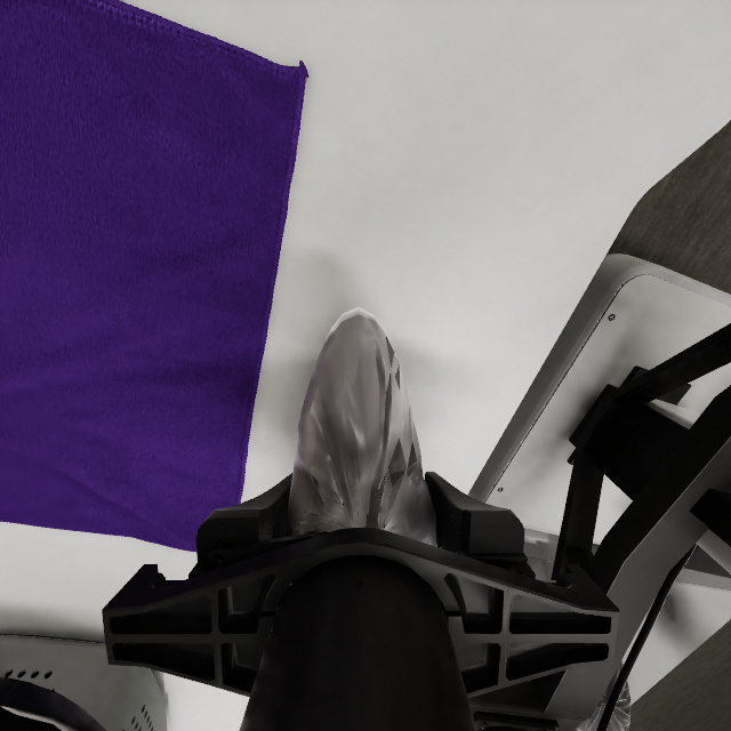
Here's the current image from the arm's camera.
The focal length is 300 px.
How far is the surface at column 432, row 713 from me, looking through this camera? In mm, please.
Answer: 60 millimetres.
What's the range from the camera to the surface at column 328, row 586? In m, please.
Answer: 0.086 metres.
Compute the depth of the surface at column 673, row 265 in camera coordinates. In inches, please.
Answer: 36.4 inches.
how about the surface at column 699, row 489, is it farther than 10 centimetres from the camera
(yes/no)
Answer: Yes.
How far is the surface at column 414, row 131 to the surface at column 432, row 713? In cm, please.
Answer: 21.0 centimetres.
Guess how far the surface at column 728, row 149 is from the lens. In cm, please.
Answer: 81.2 centimetres.
